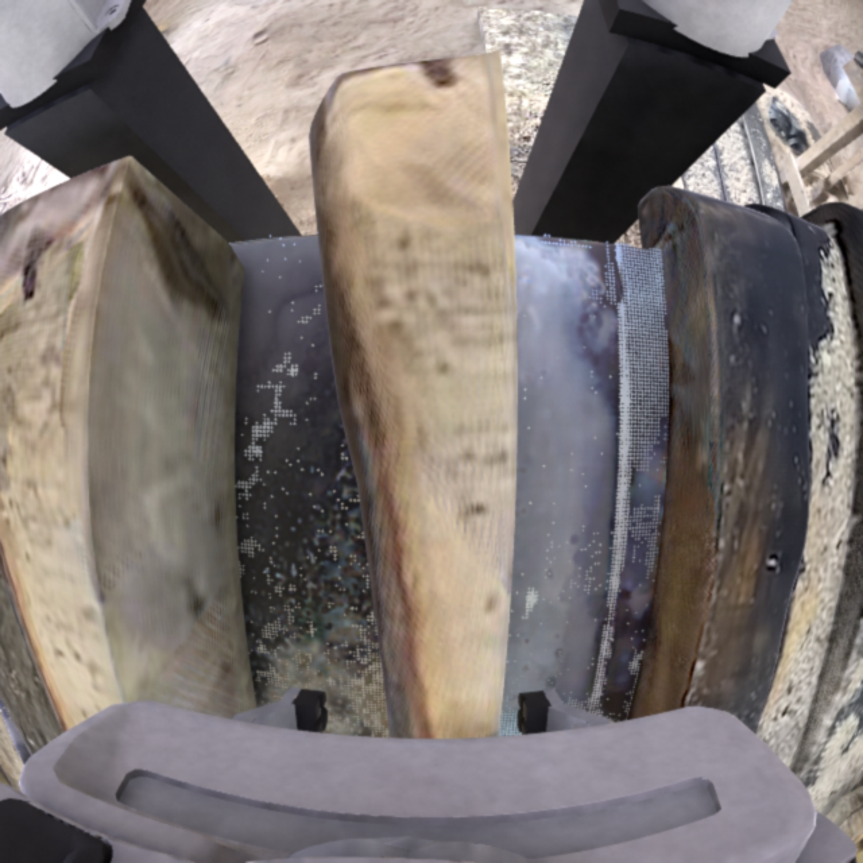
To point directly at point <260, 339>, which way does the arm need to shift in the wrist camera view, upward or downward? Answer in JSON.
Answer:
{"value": "up"}
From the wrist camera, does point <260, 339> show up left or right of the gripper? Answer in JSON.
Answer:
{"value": "left"}
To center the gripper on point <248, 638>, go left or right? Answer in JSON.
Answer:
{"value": "left"}
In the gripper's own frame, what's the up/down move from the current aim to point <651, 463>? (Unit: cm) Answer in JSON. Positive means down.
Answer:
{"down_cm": -10.3}
